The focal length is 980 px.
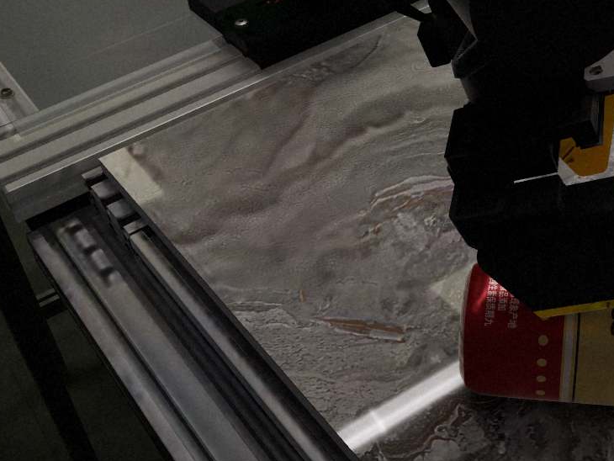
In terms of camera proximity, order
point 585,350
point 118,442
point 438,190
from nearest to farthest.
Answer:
point 585,350 → point 438,190 → point 118,442

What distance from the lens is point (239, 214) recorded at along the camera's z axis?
663mm

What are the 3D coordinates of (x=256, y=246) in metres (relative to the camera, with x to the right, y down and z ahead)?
(-0.033, 0.010, 0.636)

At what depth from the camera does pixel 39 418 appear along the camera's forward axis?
155.1 centimetres

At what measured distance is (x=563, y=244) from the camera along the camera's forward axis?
38.0 centimetres

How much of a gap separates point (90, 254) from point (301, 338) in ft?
0.723

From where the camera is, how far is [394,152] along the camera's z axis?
694 mm

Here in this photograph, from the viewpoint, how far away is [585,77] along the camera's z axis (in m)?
0.382

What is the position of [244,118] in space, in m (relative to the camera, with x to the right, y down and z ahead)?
(-0.048, -0.086, 0.751)

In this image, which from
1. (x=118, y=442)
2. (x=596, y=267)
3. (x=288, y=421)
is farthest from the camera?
(x=118, y=442)

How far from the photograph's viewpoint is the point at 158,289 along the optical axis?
67.3 cm

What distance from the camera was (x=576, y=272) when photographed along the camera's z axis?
386 millimetres

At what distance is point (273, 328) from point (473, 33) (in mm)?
316

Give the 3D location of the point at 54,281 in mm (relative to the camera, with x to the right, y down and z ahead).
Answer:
(-183, 37, 708)

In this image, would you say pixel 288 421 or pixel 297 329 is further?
pixel 297 329

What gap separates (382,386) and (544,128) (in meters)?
0.203

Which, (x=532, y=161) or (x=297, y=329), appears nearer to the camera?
(x=532, y=161)

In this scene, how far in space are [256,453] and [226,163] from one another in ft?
0.743

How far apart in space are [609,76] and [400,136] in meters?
0.335

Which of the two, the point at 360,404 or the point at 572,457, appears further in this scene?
the point at 360,404

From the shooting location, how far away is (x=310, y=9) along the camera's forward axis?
2.679 feet

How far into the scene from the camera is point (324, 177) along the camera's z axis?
0.683 meters

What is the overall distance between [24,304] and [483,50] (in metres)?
0.944
